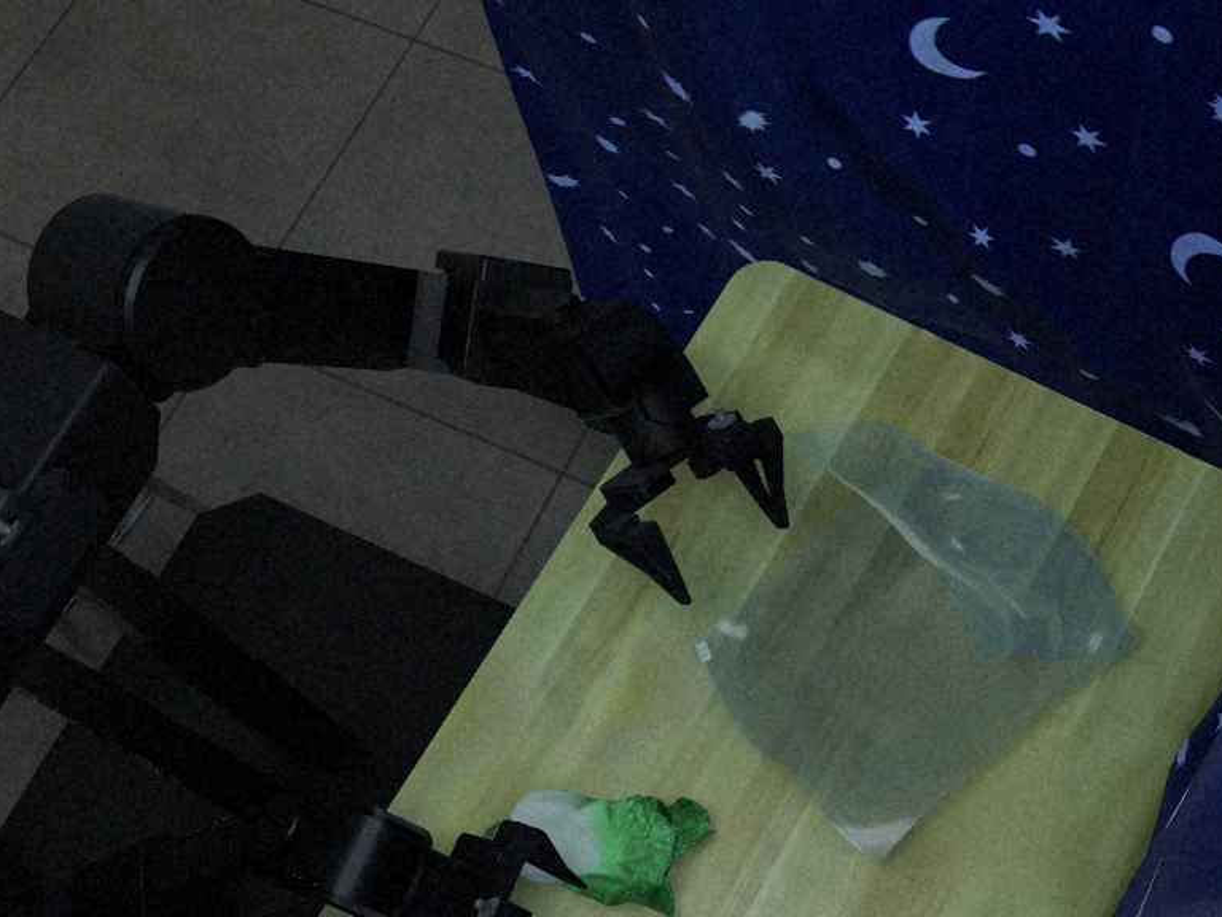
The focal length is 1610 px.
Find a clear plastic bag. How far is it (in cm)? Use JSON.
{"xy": [883, 628], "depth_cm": 147.6}
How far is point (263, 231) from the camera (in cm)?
258.3
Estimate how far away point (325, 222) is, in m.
2.581
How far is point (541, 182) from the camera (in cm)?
258.1
